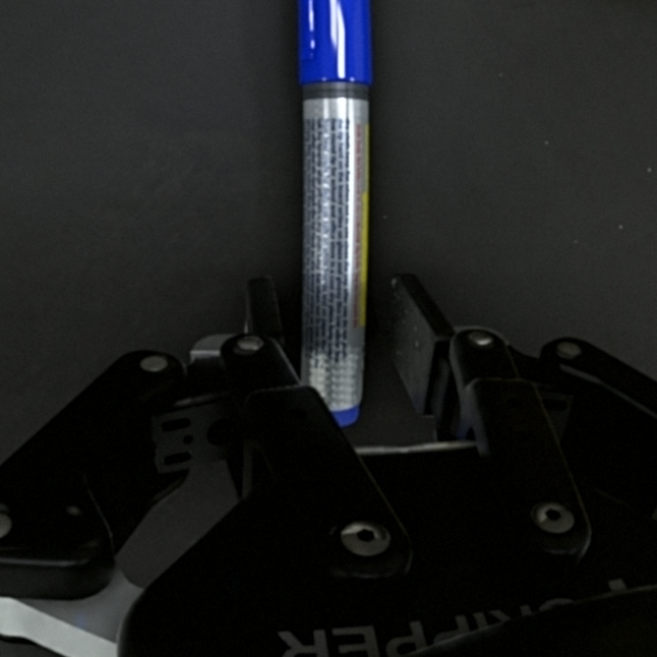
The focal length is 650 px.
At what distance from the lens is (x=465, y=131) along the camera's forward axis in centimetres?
17.6

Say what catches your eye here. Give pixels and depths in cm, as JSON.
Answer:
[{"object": "marker", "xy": [344, 296], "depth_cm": 16.4}]

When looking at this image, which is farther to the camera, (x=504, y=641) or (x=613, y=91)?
(x=613, y=91)

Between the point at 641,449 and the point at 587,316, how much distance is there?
86 mm

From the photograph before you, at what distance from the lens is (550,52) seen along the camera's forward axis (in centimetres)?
17.5

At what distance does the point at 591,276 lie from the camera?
0.19 metres

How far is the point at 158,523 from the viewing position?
19.0 centimetres

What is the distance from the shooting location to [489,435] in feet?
0.32

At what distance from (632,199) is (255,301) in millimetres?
127

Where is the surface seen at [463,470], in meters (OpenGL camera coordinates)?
(0.021, -0.022, -0.098)

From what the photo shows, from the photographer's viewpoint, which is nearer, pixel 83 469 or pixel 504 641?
pixel 504 641

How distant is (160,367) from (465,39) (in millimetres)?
127

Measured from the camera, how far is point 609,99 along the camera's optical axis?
182 mm

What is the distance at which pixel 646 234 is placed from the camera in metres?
0.20

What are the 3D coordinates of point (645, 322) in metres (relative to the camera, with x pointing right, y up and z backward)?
(0.108, 0.000, -0.203)

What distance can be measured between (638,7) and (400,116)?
94 mm

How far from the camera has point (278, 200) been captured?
0.564 feet
